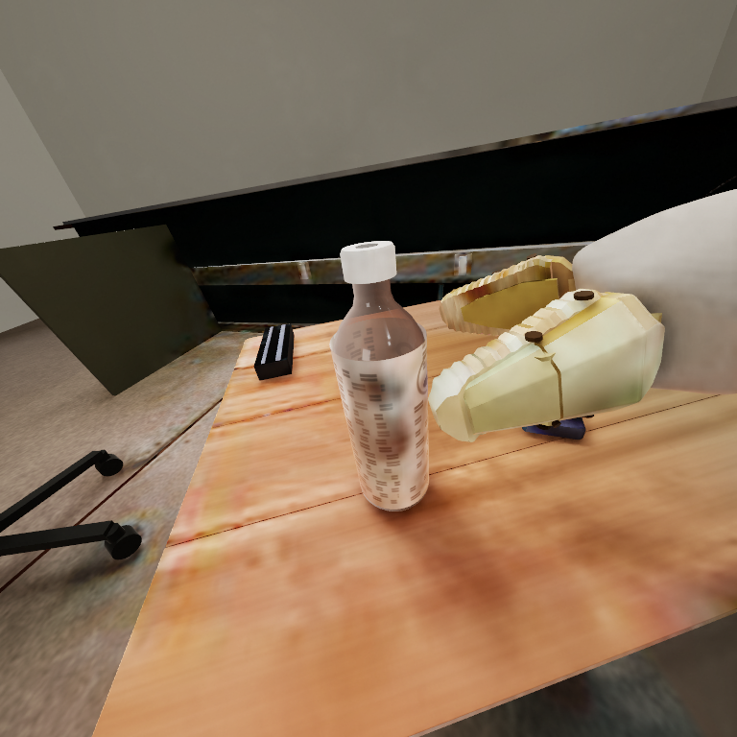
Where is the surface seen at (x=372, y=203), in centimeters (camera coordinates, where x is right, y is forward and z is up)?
(2.1, 134.6, 78.8)

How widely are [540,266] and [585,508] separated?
0.662 ft

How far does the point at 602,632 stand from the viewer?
169 millimetres

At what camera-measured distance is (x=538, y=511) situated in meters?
0.234

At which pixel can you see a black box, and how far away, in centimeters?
(270, 359), 46.5 centimeters

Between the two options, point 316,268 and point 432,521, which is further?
point 316,268

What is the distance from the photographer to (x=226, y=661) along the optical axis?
7.05 inches

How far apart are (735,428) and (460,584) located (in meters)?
0.324

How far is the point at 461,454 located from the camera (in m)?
0.293

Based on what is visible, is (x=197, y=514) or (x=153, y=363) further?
(x=153, y=363)

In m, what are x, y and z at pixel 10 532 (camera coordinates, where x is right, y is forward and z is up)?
(-1.030, 0.807, -0.470)

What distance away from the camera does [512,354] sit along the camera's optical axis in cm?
11.3

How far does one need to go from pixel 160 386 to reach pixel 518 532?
5.520ft

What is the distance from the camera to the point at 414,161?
116.2cm

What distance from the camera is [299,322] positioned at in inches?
74.23

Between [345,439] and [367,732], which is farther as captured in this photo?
[345,439]

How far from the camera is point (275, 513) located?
26.2 cm

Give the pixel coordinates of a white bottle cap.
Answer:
(368, 259)

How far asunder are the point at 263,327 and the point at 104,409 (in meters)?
0.938
